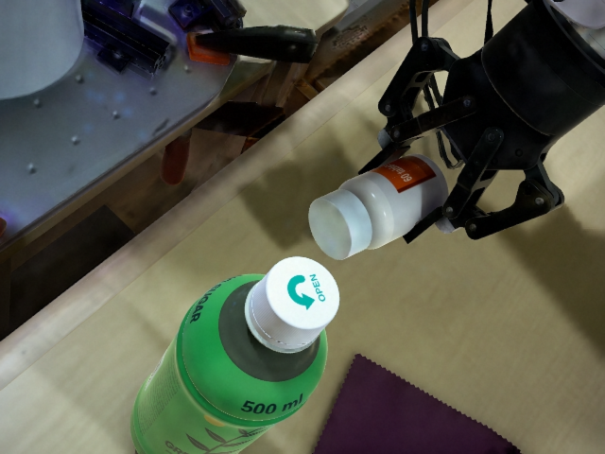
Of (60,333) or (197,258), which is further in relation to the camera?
(197,258)

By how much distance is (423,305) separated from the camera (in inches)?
21.47

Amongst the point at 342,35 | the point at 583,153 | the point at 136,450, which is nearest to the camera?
the point at 136,450

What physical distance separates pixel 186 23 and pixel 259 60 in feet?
0.240

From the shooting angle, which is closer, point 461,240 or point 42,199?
point 42,199

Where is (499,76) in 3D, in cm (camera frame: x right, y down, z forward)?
(11.4, -8.7, 41.9)

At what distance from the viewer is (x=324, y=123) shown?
23.45 inches

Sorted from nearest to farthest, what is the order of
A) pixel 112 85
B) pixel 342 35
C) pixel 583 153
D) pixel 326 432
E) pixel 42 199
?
pixel 326 432 → pixel 42 199 → pixel 112 85 → pixel 583 153 → pixel 342 35

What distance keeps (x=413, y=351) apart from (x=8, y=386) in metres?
0.271

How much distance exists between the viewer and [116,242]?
121.7 cm

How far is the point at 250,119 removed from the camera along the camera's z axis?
2.288 feet

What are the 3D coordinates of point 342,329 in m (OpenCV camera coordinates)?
(0.028, 0.072, 0.511)

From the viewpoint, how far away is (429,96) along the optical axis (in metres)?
0.614

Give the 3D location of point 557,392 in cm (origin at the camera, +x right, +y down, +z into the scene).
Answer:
(19.3, 12.6, 55.1)

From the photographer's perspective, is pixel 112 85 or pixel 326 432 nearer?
pixel 326 432

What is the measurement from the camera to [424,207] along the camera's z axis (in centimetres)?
49.7

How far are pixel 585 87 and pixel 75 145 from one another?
1.143ft

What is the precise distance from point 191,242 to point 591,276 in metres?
0.347

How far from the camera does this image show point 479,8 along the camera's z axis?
0.744 m

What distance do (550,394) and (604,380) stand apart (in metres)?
0.057

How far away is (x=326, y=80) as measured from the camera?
1066mm

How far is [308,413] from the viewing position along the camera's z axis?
47.3 cm

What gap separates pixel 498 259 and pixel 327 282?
0.351m
